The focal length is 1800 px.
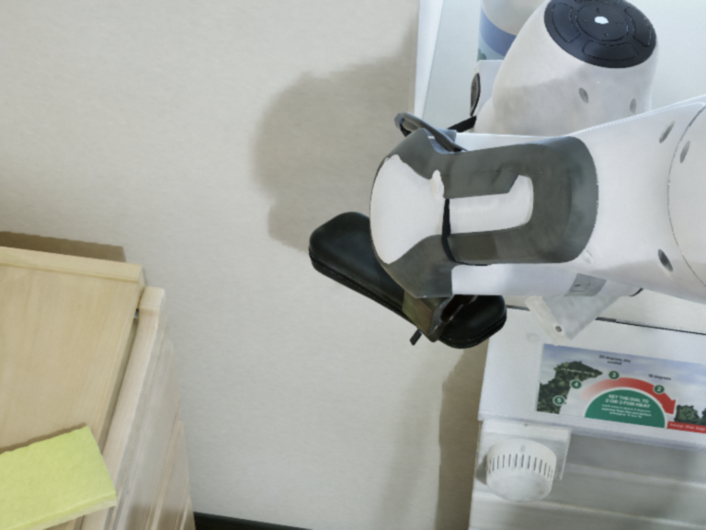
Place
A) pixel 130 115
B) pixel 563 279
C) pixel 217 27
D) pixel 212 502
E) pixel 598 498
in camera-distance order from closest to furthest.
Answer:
pixel 563 279, pixel 217 27, pixel 130 115, pixel 598 498, pixel 212 502

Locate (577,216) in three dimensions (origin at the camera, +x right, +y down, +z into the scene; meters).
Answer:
(0.108, -0.023, 0.862)

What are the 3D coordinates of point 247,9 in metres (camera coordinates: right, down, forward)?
(-0.085, -0.206, 1.453)

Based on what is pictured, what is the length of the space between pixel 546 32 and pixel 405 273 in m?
0.16

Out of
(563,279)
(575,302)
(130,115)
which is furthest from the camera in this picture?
(130,115)

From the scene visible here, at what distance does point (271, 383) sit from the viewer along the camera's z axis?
1.89 metres

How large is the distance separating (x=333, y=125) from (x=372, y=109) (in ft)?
0.14

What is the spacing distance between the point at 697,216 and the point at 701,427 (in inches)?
34.26

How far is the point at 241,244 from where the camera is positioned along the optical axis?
1705 mm

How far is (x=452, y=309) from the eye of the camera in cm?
129.0

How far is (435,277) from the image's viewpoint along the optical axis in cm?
102.4

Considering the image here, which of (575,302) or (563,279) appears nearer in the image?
(563,279)

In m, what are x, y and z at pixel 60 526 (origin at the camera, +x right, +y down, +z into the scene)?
(-0.232, 0.208, 1.427)

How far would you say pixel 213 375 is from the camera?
1.90 m

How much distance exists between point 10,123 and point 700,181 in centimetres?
95.6

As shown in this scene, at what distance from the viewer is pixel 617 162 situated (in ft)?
2.81

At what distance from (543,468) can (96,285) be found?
433mm

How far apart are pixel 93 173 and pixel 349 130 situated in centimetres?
26.1

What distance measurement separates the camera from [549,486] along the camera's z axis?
1633 millimetres

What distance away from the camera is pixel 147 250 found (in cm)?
173.8

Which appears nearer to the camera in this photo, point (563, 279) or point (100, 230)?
point (563, 279)

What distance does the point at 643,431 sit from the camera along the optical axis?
1.62 meters

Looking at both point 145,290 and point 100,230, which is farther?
point 100,230
